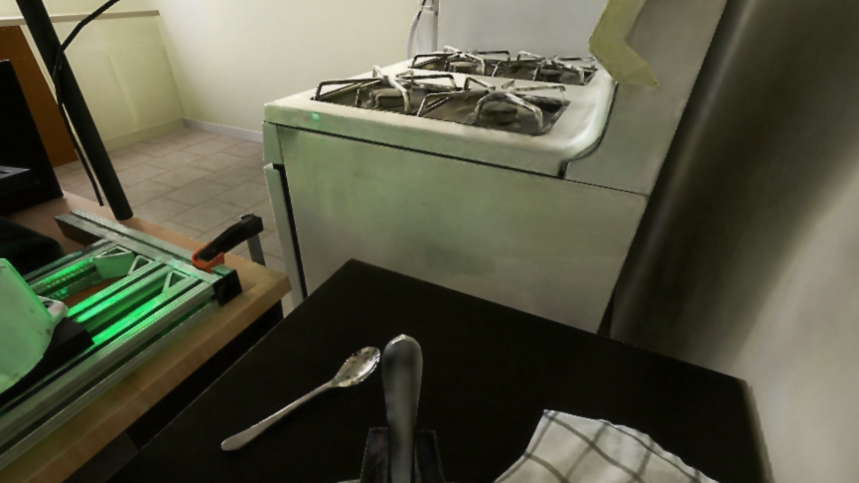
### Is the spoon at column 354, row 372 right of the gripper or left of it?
Going by the photo, left.

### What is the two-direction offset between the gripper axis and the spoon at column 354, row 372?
Move the gripper 2.0 in to the left and 3.6 in down.

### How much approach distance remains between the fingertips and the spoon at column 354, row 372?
About 10.8 in along the axis.

